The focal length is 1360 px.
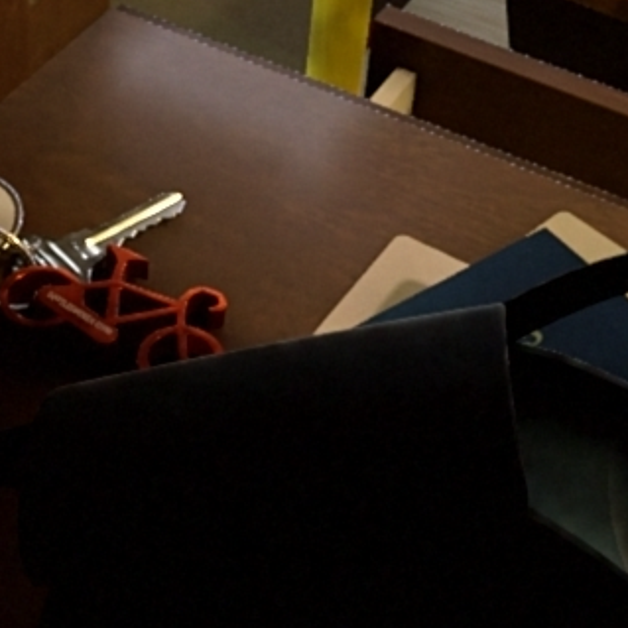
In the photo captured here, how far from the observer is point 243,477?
172 mm

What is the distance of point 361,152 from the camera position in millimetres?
374

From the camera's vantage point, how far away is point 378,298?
0.335 metres

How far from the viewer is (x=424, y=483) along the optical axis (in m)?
0.166

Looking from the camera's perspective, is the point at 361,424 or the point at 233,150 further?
the point at 233,150

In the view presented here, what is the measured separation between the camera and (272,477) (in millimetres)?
171

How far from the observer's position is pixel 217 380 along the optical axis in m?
0.183

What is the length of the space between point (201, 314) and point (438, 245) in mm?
65

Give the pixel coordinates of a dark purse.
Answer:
(394,461)

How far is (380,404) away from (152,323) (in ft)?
0.507

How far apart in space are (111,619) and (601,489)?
0.241 ft

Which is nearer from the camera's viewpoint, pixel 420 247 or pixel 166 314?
pixel 166 314

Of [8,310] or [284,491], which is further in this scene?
[8,310]

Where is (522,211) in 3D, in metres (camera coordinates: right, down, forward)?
(0.056, -0.027, 0.362)

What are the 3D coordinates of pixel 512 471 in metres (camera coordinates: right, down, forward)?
(0.024, 0.019, 0.164)

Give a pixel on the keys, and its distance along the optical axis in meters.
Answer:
[54,270], 0.323 meters

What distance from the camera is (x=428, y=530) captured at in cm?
17.2

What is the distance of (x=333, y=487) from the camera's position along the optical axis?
6.63 inches

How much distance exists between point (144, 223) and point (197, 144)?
36mm
